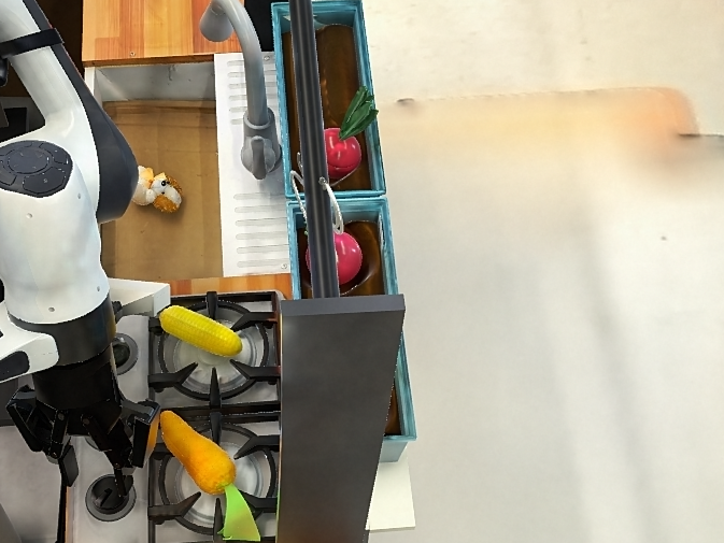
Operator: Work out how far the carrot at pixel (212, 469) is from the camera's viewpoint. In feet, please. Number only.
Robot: 3.8
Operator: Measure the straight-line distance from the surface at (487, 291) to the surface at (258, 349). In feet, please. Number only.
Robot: 2.6
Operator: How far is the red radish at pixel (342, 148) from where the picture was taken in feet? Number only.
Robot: 4.1
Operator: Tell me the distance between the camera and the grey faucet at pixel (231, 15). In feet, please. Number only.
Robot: 4.2
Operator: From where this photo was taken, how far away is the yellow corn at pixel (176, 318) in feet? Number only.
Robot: 4.1
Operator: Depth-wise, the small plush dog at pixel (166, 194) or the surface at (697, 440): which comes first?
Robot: small plush dog at pixel (166, 194)
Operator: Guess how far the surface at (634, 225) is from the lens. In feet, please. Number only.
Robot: 6.9
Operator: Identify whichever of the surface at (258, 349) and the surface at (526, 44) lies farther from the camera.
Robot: surface at (526, 44)
